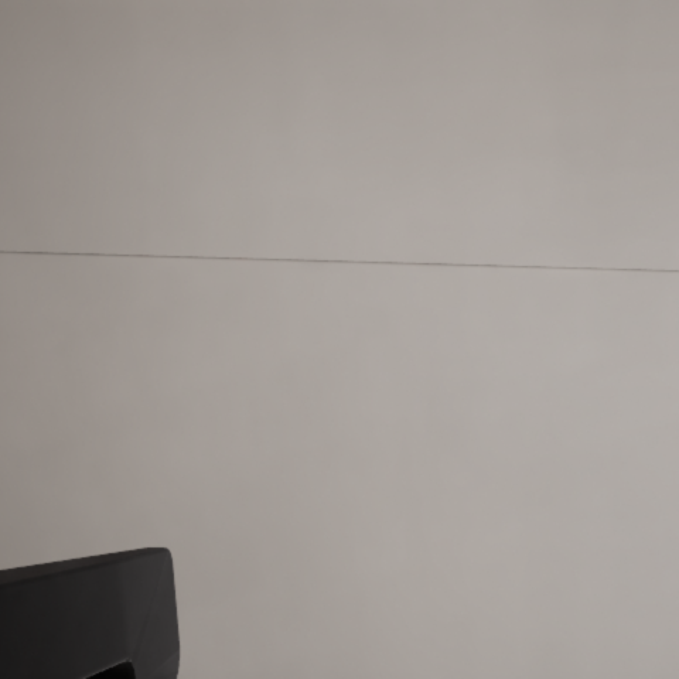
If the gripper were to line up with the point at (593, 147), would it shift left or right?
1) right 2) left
1) right

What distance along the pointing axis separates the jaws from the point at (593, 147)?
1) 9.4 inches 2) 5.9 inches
1) 9.4 inches

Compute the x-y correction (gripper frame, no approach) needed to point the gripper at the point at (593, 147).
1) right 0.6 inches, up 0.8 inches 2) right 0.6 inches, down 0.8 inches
1) right 0.6 inches, up 0.8 inches

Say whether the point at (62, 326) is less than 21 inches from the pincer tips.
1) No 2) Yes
2) Yes

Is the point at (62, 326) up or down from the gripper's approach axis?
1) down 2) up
1) down

